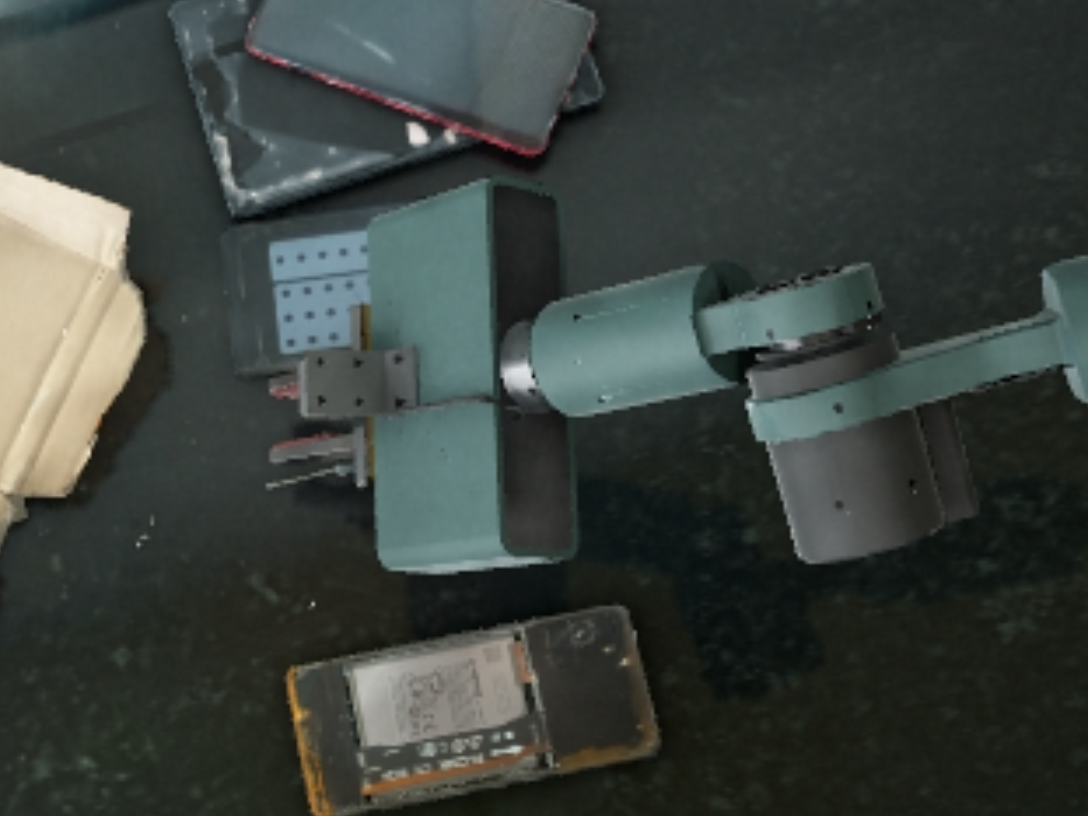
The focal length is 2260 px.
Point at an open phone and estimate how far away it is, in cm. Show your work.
Location: (592, 660)
Endpoints: (297, 747), (643, 678)
Apparent size = √((643 - 297)² + (747 - 678)²) = 353 px
Physical size ≈ 15.9 cm
Depth = focal length × physical size / apparent size = 2260 × 15.9 / 353 = 101.8 cm
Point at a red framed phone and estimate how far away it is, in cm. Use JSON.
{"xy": [491, 64], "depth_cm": 107.9}
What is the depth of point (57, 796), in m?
1.03
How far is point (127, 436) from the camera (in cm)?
107.0
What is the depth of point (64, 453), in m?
1.05
